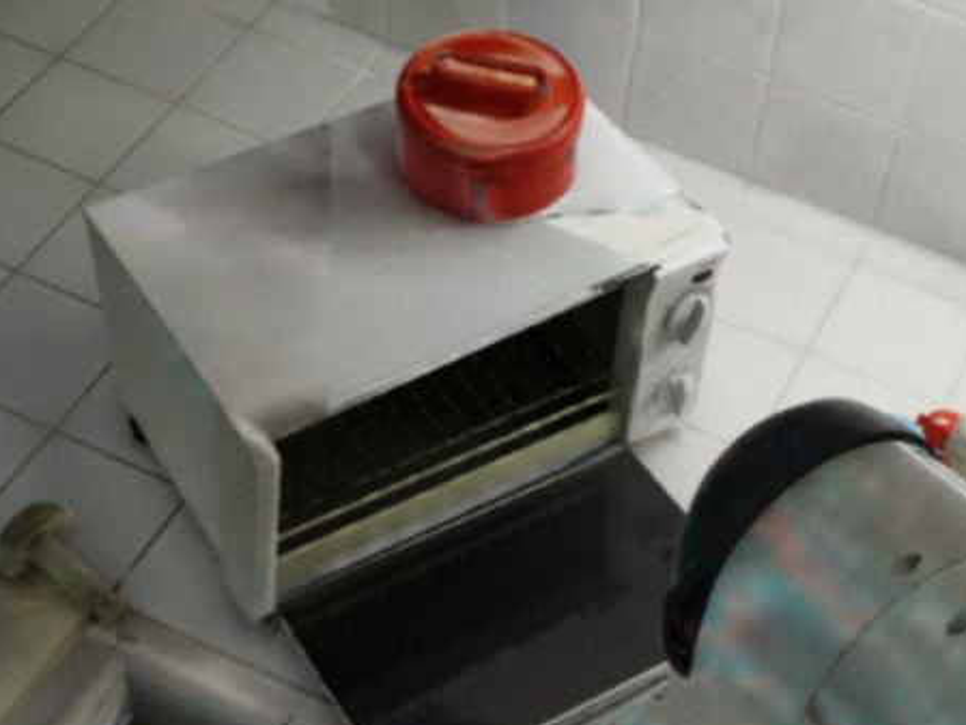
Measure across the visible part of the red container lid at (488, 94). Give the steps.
Actual size ~ 12.0 cm
Edge pixels: (395, 94), (584, 94)
Size in pixels = 584 - 395 = 189 px
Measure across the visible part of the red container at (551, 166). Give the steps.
Actual size ~ 11.5 cm
Edge pixels: (398, 161), (576, 167)
Size in pixels = sqrt((576 - 398)**2 + (167 - 161)**2) = 178 px
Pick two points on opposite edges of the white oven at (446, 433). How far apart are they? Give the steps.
Actual size ~ 36.1 cm
Edge pixels: (199, 522), (709, 340)
Size in pixels = sqrt((709 - 199)**2 + (522 - 340)**2) = 542 px
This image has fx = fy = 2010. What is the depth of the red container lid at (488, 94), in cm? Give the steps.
Depth = focal length * actual size / size in pixels = 2010 * 12.0 / 189 = 127.6 cm
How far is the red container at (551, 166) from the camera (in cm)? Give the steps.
Depth = focal length * actual size / size in pixels = 2010 * 11.5 / 178 = 129.9 cm
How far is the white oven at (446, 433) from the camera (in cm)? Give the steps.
Depth = focal length * actual size / size in pixels = 2010 * 36.1 / 542 = 133.9 cm
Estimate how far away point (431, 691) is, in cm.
125.7
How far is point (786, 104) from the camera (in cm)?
156.0
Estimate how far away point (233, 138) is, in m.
1.604
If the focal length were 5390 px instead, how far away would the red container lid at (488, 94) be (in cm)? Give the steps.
Depth = focal length * actual size / size in pixels = 5390 * 12.0 / 189 = 342.2 cm
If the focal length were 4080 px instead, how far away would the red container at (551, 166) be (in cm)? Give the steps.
Depth = focal length * actual size / size in pixels = 4080 * 11.5 / 178 = 263.6 cm
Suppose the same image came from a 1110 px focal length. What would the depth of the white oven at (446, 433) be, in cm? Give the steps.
Depth = focal length * actual size / size in pixels = 1110 * 36.1 / 542 = 73.9 cm
